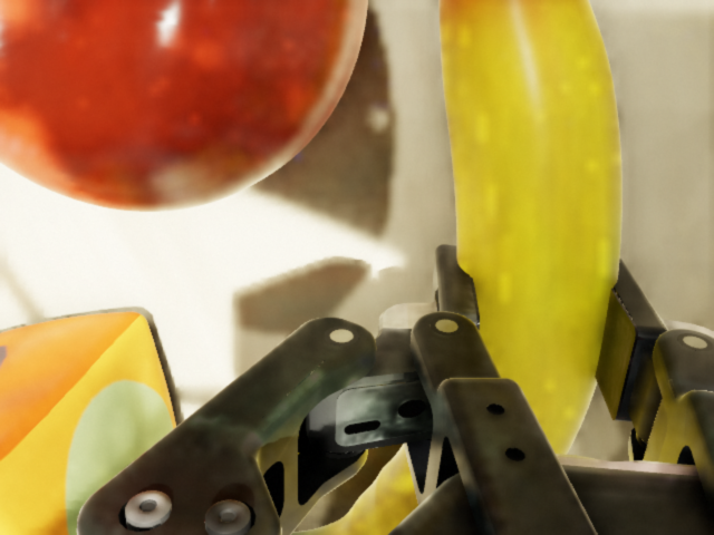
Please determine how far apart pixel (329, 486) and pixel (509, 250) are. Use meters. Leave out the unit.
0.06
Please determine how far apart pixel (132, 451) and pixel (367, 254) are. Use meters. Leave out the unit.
0.07
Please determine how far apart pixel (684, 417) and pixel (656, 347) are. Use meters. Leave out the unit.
0.02
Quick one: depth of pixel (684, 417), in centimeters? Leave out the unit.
10
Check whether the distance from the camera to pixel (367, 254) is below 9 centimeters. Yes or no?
no
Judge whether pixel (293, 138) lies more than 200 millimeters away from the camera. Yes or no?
no
